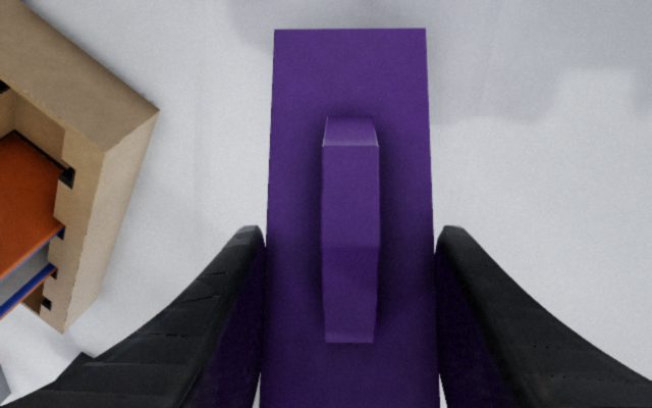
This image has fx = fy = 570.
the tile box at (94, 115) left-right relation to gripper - left
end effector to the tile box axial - 3.4 inches
